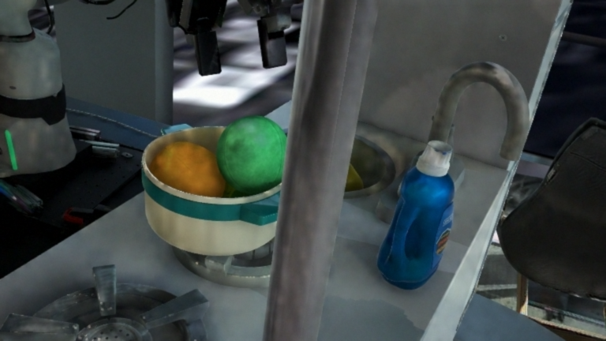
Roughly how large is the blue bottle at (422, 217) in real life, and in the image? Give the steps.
Actual size ≈ 10.2 cm
Endpoints: (399, 288), (436, 176)
Size in the image = sqrt((436 - 399)^2 + (288 - 176)^2) = 118 px
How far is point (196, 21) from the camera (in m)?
0.53
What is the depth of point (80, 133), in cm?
127.6
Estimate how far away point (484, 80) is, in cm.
56.2
